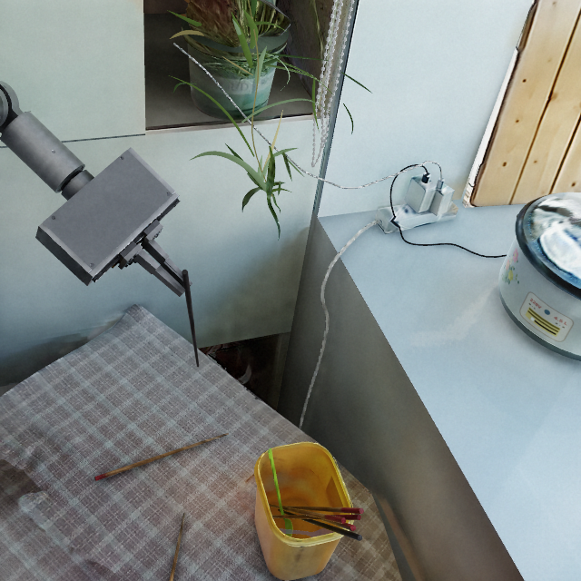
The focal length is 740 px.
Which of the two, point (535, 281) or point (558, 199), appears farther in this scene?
point (558, 199)

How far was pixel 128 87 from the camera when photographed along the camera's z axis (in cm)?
107.6

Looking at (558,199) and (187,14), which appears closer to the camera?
(187,14)

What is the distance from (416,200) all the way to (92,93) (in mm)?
609

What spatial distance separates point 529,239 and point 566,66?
36.4cm

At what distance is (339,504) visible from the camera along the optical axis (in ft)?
3.425

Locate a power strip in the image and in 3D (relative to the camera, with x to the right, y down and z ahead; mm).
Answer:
[427,202], at (251, -161, 1365)

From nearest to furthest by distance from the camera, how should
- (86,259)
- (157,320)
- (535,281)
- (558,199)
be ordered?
1. (86,259)
2. (535,281)
3. (558,199)
4. (157,320)

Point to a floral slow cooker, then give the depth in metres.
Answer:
(529, 278), 1.149 metres

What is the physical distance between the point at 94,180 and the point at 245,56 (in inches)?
12.96

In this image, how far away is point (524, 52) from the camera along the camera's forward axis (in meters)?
1.257

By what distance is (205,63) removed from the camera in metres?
1.105

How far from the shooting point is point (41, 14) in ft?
3.158

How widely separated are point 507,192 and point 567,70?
0.256m

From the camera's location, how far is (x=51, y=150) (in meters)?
0.857

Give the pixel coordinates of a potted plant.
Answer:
[230, 32]

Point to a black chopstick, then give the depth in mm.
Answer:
(188,290), 898 mm

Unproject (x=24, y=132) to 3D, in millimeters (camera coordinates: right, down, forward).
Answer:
(-305, -181, 851)

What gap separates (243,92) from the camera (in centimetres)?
113.4

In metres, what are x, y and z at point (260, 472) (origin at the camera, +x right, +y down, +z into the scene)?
(-0.042, 0.262, 1.067)

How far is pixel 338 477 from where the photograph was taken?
3.422 ft
